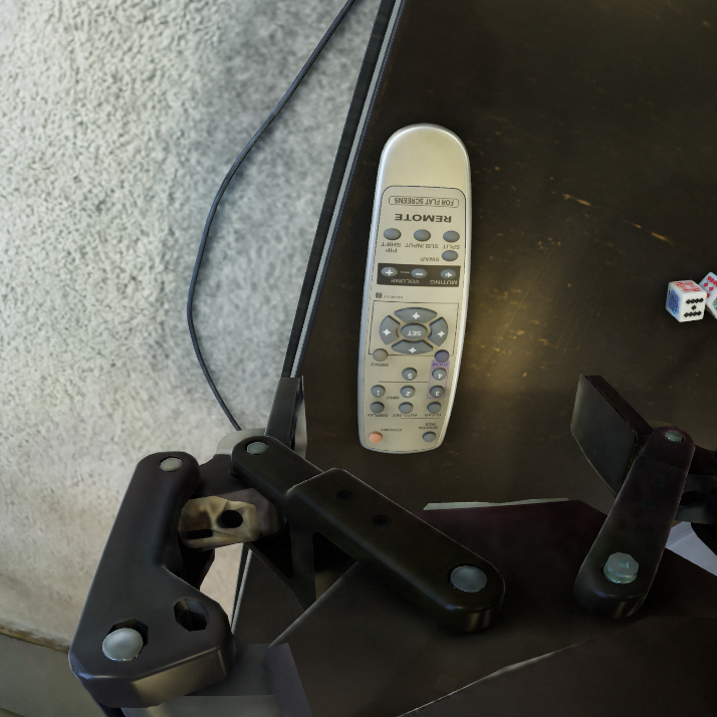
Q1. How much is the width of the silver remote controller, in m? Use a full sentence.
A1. The silver remote controller is roughly 0.045 m across.

